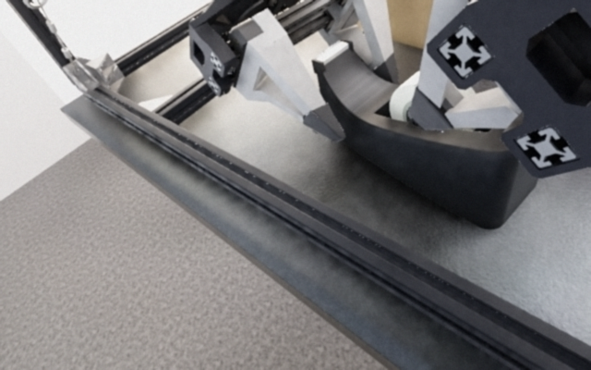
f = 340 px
Let me know whether point (179, 235) is farther from the camera than 60 cm. Reply YES or NO.

YES.

Let me know whether point (40, 243) is farther from the camera than 80 cm. Reply YES or NO.

YES.

Let me know whether point (331, 259) is farther from the camera than 30 cm. Reply YES or NO.

NO.

Let me know whether point (479, 368) is farther from the camera than 8.1 cm. Reply YES or NO.

YES.

Let me know whether point (519, 23) is farther from the camera than 5 cm. Reply YES or NO.

YES.

Let me know whether point (9, 331) is farther from the camera than 230 cm. Reply YES or NO.

NO.

How much is the distance from point (40, 243) to point (331, 259)?

160 cm.

